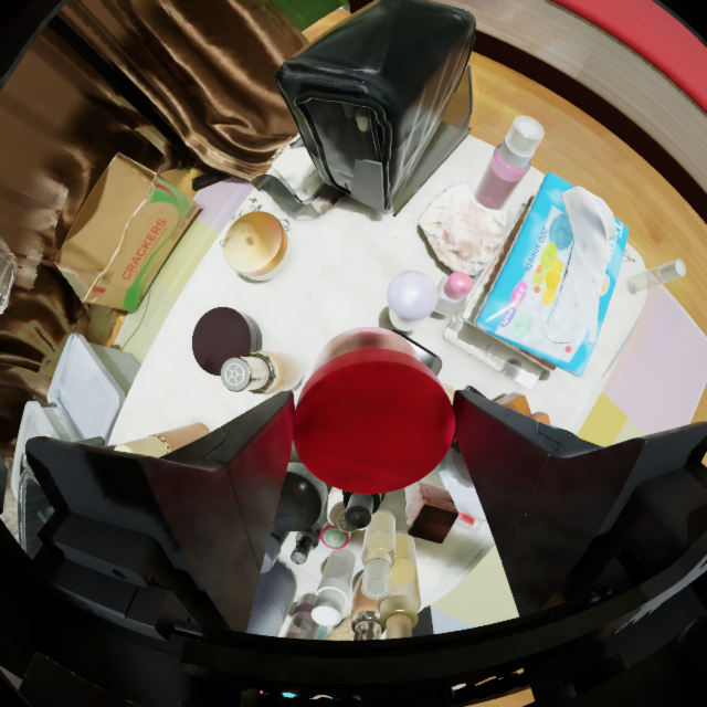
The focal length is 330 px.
The depth at the black bag seen at (388, 87) is 0.170m.
The distance between the lens and the cardboard box seen at (123, 239) is 0.622m.
Of the point at (366, 77) and the red round jar lid seen at (392, 422), the one sitting further away is the point at (366, 77).
The 3D distance between the cardboard box seen at (123, 239) and the point at (283, 429) comes to 0.808m.
The actual distance between the pink bottle seen at (496, 176) and the black bag seen at (388, 87) is close to 0.127m.
The dark maroon compact seen at (219, 337) is at a depth of 0.324m.
